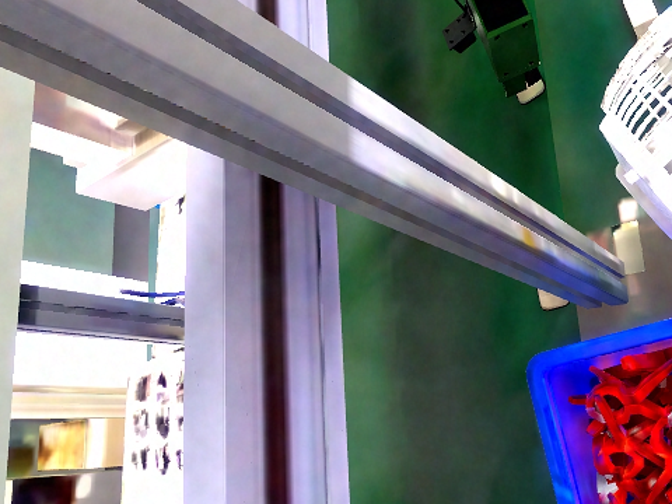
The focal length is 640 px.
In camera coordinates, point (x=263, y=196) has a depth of 33.6 cm.
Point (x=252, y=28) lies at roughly 26.4 cm from the camera.
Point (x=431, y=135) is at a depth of 36.6 cm.
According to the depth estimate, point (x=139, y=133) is 104.0 cm from the camera.
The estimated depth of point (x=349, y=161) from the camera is 30.1 cm.
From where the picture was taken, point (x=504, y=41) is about 58.6 cm away.
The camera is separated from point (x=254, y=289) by 31.5 cm.
